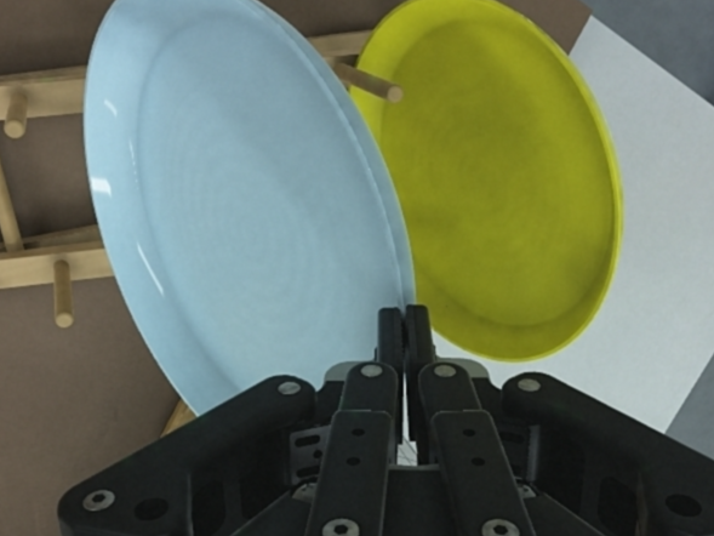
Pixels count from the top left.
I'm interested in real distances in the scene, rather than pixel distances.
est. distance the point at (353, 141) to the point at (703, 135) ... 0.537 m
depth at the point at (340, 372) ... 0.188 m
less depth (the point at (401, 480) vs the point at (316, 154)) ... the point at (401, 480)
depth at the point at (695, 429) ... 1.976 m
